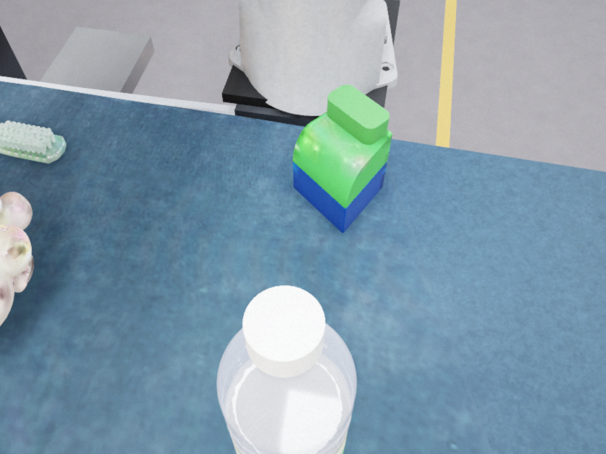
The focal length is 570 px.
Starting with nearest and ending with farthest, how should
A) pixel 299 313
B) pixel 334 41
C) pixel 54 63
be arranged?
pixel 299 313, pixel 334 41, pixel 54 63

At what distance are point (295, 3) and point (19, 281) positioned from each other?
1.051 ft

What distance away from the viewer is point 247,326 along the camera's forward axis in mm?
207

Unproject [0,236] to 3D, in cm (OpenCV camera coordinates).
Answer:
(-20.9, 0.6, 39.1)

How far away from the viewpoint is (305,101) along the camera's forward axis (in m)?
0.572

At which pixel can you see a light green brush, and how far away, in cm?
(43,150), 54.3 cm

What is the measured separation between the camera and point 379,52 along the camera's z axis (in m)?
0.568

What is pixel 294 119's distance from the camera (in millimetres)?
592

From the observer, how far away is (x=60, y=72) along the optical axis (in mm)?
681

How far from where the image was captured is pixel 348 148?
466 mm

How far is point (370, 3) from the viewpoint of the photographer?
1.738 ft

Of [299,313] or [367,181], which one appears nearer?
[299,313]

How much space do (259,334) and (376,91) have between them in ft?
1.452

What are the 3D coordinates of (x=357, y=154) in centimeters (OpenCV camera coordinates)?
(4.5, -5.9, 46.3)

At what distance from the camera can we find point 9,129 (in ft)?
1.809

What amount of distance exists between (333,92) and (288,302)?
302 mm

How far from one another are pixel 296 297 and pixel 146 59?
59.5 cm

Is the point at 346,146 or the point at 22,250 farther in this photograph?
the point at 346,146
